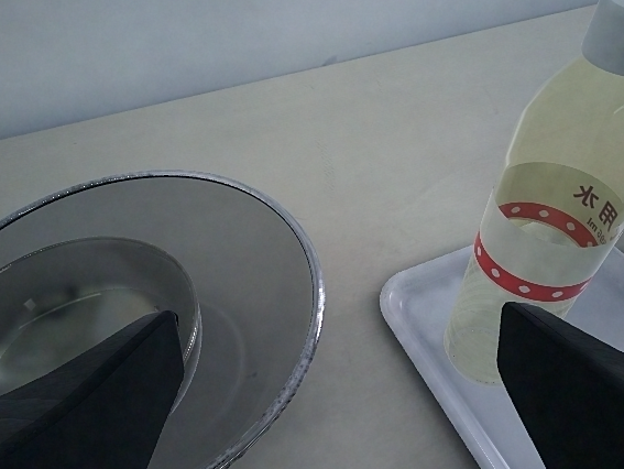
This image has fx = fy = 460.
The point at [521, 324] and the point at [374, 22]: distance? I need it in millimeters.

554

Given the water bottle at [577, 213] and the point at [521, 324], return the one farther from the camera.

water bottle at [577, 213]

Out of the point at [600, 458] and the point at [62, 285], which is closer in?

point at [600, 458]

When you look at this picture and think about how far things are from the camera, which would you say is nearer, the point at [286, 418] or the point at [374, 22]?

point at [286, 418]

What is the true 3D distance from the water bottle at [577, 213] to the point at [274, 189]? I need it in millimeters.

290

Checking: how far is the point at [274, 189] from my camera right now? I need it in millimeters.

427

